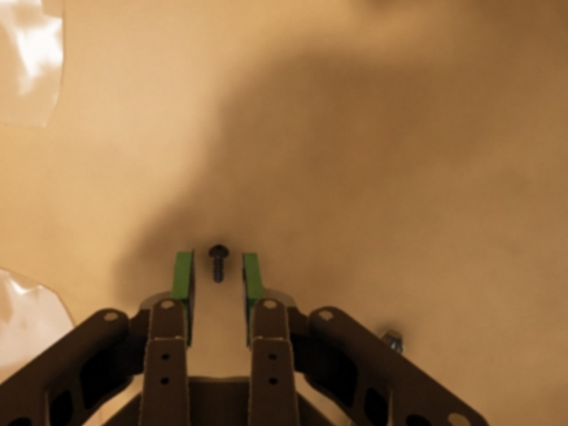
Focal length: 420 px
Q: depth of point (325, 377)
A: 14.8 centimeters or so.
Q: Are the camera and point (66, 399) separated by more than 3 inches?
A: Yep.
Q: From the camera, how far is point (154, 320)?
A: It's roughly 13.4 centimeters from the lens.
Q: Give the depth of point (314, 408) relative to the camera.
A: Estimated at 11.3 centimeters.
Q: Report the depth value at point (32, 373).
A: It's 10.9 centimeters away.
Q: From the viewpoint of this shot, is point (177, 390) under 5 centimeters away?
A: Nope.
